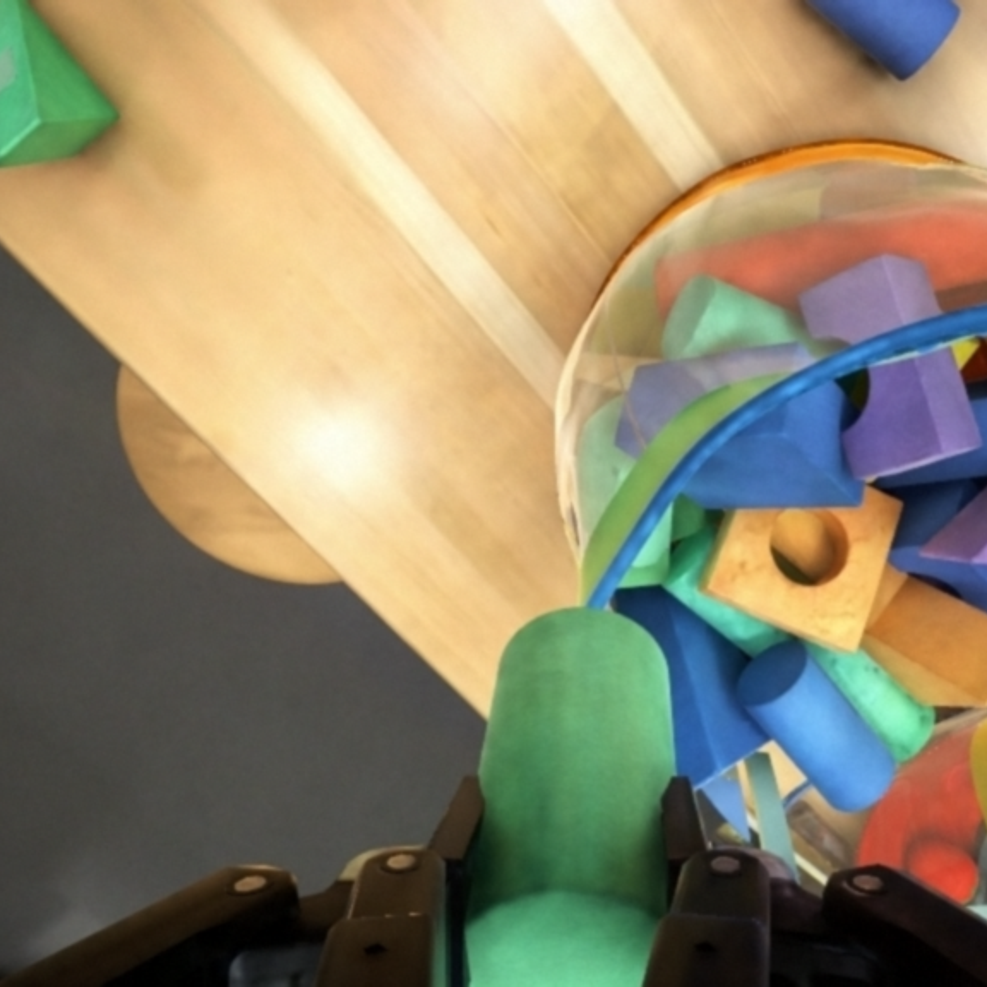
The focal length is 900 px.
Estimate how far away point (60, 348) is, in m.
1.573
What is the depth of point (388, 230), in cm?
49.1
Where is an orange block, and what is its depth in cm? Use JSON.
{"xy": [854, 590], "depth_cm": 40.3}
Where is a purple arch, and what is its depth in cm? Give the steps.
Position in the image: (917, 394)
Edge pixels: (841, 432), (966, 395)
Apparent size = sqrt((966 - 841)^2 + (432 - 395)^2) = 130 px
Physical size: about 5.0 cm
Depth = focal length * physical size / apparent size = 900 * 5.0 / 130 = 34.6 cm
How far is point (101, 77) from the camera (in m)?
0.462
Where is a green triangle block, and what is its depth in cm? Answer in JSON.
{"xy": [41, 117], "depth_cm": 40.7}
